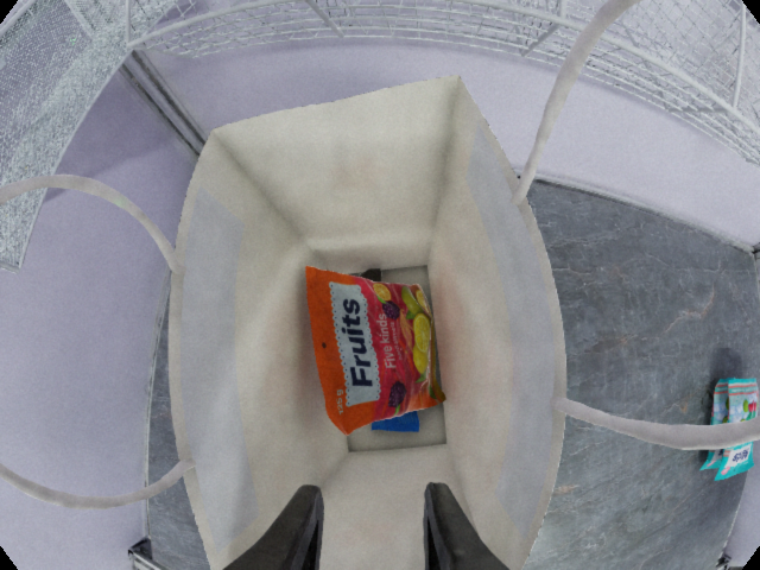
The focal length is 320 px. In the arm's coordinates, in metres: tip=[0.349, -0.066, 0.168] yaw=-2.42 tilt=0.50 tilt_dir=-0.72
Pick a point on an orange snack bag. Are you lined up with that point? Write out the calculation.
Orange snack bag: pixel (378, 363)
Spot straight below the gripper: (390, 414)
Offset right in the picture ≈ -0.009 m
Offset up in the picture ≈ 0.045 m
Picture right, in the arm's axes = (cos(yaw), sin(yaw)) = (cos(-2.42), sin(-2.42)) = (-0.751, -0.661)
Picture up, in the arm's axes = (-sin(yaw), cos(yaw)) = (0.661, -0.751)
Move = offset right · picture right + offset up · picture up = -0.009 · (-0.751, -0.661) + 0.045 · (0.661, -0.751) = (0.037, -0.028) m
New position = tip + move = (0.349, -0.066) + (0.037, -0.028) = (0.386, -0.094) m
Distance to move = √(0.037² + (-0.028)²) = 0.046 m
Lined up (within 0.02 m)? 0.046 ≥ 0.02, so no
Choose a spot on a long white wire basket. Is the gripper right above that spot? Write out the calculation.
Long white wire basket: pixel (529, 12)
Spot straight below the gripper: (390, 414)
Offset right in the picture ≈ 0.063 m
Offset up in the picture ≈ 0.172 m
Picture right, in the arm's axes = (cos(yaw), sin(yaw)) = (cos(-2.42), sin(-2.42)) = (-0.751, -0.661)
Picture up, in the arm's axes = (-sin(yaw), cos(yaw)) = (0.661, -0.751)
Move = offset right · picture right + offset up · picture up = 0.063 · (-0.751, -0.661) + 0.172 · (0.661, -0.751) = (0.066, -0.171) m
New position = tip + move = (0.349, -0.066) + (0.066, -0.171) = (0.415, -0.237) m
Distance to move = √(0.066² + (-0.171)²) = 0.183 m
Lined up (within 0.02 m)? 0.183 ≥ 0.02, so no
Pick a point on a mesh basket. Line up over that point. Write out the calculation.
Mesh basket: pixel (109, 77)
Spot straight below the gripper: (390, 414)
Offset right in the picture ≈ -0.194 m
Offset up in the picture ≈ 0.223 m
Picture right, in the arm's axes = (cos(yaw), sin(yaw)) = (cos(-2.42), sin(-2.42)) = (-0.751, -0.661)
Picture up, in the arm's axes = (-sin(yaw), cos(yaw)) = (0.661, -0.751)
Move = offset right · picture right + offset up · picture up = -0.194 · (-0.751, -0.661) + 0.223 · (0.661, -0.751) = (0.293, -0.039) m
New position = tip + move = (0.349, -0.066) + (0.293, -0.039) = (0.642, -0.105) m
Distance to move = √(0.293² + (-0.039)²) = 0.296 m
Lined up to begin with (within 0.02 m)? 0.296 ≥ 0.02, so no
